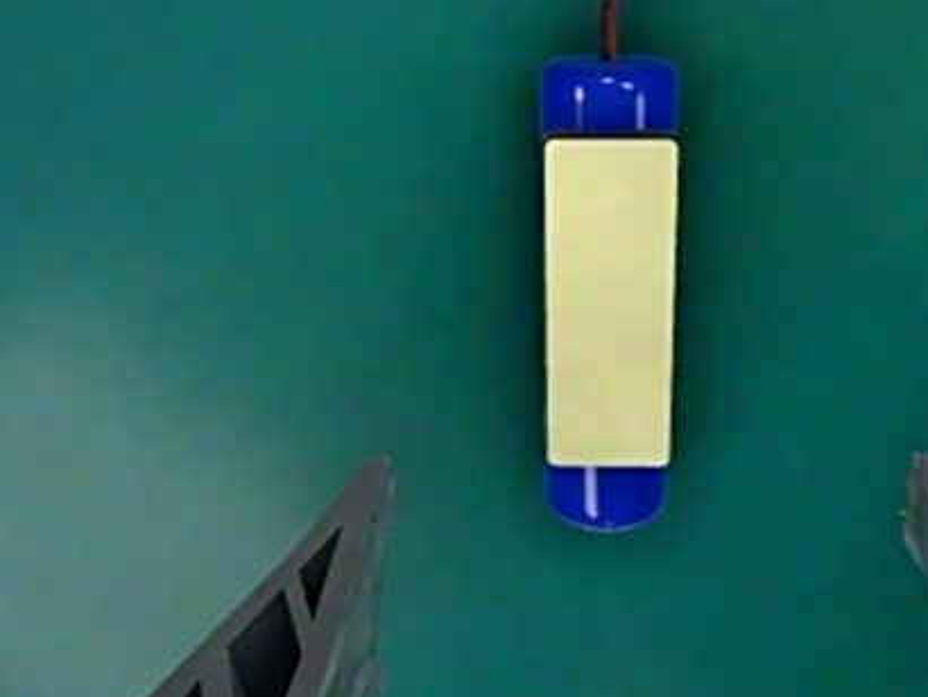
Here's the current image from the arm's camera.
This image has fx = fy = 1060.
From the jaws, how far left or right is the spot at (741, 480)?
right by 1.8 centimeters
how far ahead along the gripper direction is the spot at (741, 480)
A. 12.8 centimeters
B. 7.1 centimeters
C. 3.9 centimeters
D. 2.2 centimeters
C
